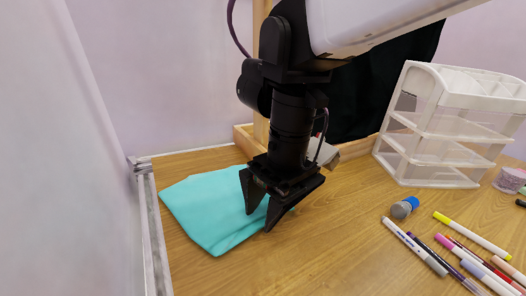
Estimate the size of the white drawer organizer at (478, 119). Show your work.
Real size: about 33.7 cm
Edge pixels: (434, 188), (478, 69)
Size in pixels = sqrt((478 - 434)^2 + (188 - 69)^2) = 127 px
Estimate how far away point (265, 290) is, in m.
0.262
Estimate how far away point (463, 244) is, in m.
0.366
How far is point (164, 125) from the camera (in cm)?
50.5
